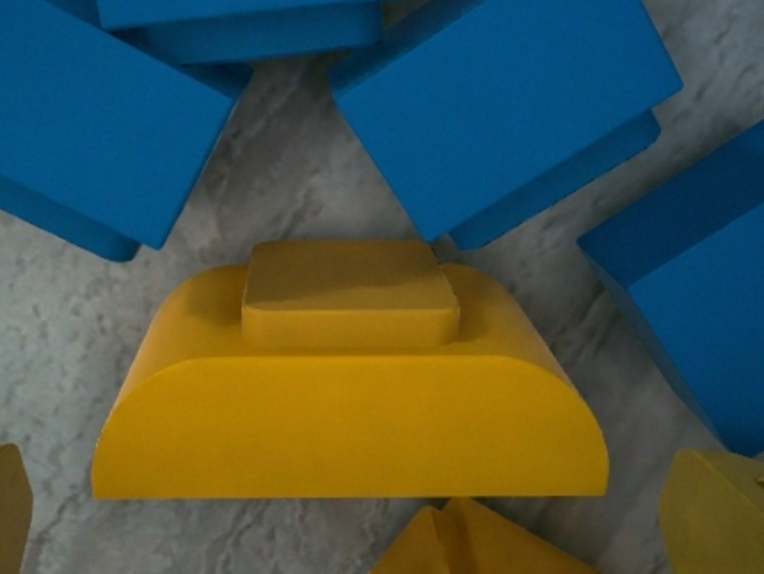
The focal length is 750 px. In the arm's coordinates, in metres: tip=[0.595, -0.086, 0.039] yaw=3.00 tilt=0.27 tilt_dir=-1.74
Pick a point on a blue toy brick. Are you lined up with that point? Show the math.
Blue toy brick: pixel (453, 116)
Where the gripper would land: (337, 368)
Error right in the image ≈ 0.011 m
Error up in the image ≈ 0.046 m
Image right, in the arm's axes = (cos(yaw), sin(yaw)) = (cos(3.00), sin(3.00)) = (-0.990, 0.141)
Image up, in the arm's axes = (-sin(yaw), cos(yaw)) = (-0.141, -0.990)
Move = error right × image right + error up × image up = 0.011 × (-0.990, 0.141) + 0.046 × (-0.141, -0.990) = (-0.017, -0.044) m
Target = tip + move = (0.595, -0.086) + (-0.017, -0.044) = (0.578, -0.130) m
Length of the move = √((-0.017)² + (-0.044)²) = 0.047 m
Lined up (within 0.02 m)? 0.047 ≥ 0.02, so no
